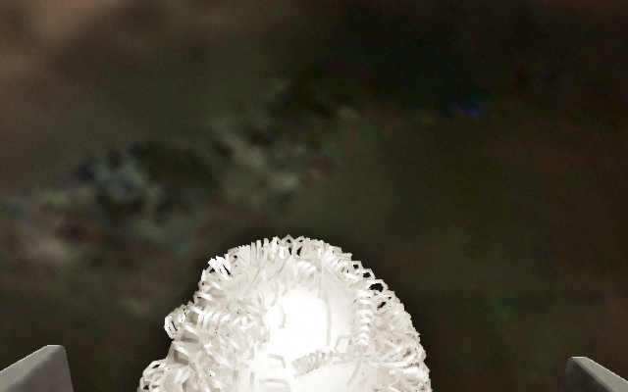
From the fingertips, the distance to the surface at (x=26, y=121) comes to 0.093 m.
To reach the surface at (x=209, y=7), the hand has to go left.
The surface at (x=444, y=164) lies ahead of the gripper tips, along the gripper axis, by 0.052 m.
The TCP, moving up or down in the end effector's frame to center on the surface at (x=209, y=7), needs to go 0.049 m up.
